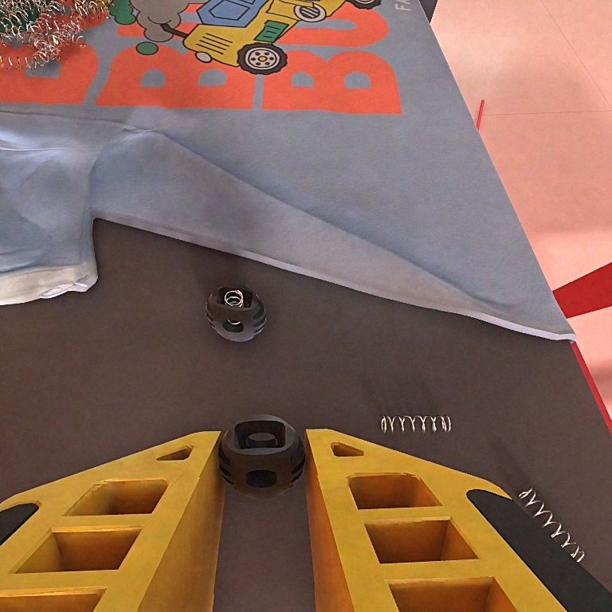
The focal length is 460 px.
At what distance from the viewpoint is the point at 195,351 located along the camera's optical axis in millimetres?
135

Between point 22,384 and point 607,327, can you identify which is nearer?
point 22,384

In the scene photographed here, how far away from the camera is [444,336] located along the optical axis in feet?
0.474

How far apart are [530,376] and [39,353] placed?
146 mm

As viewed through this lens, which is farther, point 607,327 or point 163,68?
point 607,327

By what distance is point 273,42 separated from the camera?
202mm

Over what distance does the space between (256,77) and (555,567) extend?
193mm

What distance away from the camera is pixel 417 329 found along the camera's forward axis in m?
0.145

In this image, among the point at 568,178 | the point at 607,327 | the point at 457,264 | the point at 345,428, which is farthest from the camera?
the point at 568,178

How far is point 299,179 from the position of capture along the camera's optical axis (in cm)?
16.1

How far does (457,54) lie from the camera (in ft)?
3.184

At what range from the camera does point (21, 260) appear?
0.446 feet

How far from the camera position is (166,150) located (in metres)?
0.158

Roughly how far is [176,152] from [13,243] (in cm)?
5.9

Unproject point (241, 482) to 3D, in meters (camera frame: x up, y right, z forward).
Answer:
(-0.033, -0.012, 0.086)

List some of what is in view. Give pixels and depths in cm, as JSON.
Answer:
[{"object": "dark housing", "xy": [244, 460], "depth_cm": 8.0}]

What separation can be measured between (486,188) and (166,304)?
0.408 feet

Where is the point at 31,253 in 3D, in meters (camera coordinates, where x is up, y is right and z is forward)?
(0.016, -0.082, 0.137)
